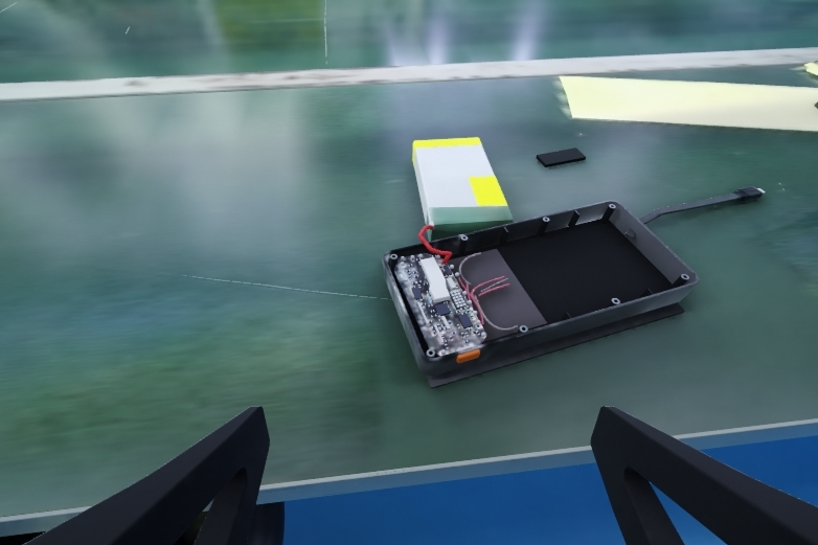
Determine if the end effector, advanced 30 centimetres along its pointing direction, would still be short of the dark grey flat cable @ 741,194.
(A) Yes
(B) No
B
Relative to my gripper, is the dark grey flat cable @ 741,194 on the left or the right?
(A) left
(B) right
B
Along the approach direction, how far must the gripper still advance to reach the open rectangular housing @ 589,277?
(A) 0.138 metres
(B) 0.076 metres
A
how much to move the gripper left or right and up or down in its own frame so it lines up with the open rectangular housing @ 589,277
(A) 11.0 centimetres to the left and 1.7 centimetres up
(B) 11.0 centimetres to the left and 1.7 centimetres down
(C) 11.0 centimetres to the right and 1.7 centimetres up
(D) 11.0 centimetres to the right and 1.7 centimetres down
D
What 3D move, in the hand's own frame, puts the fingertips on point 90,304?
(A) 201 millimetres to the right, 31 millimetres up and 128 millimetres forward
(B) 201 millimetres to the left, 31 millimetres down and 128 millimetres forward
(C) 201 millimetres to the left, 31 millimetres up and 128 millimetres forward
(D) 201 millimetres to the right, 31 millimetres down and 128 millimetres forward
B
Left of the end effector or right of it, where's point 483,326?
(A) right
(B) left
A
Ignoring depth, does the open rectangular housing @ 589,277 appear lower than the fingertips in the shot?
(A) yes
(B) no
B
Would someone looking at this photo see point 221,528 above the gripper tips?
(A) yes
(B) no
B
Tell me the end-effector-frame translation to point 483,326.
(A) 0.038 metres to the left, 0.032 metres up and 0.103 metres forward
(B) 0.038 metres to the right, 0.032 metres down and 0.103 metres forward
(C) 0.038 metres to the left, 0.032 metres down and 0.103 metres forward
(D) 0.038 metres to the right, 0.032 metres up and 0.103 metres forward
B
